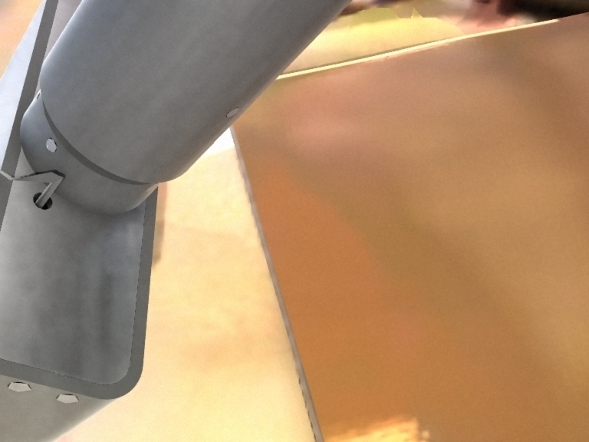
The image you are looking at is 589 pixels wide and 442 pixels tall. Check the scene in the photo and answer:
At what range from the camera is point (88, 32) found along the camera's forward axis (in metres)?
0.159

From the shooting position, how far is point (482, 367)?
0.273 metres

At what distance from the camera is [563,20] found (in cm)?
41.8

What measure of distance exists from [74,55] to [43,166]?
1.40 inches

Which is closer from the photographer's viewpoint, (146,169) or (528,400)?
(146,169)

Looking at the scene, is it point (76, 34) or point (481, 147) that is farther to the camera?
point (481, 147)

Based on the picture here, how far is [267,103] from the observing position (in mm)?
366

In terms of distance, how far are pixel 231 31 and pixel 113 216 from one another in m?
0.075

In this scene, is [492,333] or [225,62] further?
[492,333]

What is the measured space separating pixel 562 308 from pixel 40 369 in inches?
8.31

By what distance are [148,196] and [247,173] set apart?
13.2cm

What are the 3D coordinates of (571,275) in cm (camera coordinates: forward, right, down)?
(29.9, 11.6, 2.3)

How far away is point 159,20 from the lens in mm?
146

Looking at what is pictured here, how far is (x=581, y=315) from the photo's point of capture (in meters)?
0.288

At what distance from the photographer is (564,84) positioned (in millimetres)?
377

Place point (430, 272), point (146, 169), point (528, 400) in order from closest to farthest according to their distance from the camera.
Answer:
point (146, 169)
point (528, 400)
point (430, 272)

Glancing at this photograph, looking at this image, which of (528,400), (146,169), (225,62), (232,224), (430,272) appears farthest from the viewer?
(232,224)

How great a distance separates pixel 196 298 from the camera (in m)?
0.328

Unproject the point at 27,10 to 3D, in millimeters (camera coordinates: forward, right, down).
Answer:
(489, -188, -149)

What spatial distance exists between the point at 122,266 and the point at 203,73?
0.211 ft

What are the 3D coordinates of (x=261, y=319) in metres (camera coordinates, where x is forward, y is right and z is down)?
(0.314, -0.015, 0.044)

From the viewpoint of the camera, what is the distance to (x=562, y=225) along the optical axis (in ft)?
1.039

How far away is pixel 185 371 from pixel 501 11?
0.367 m
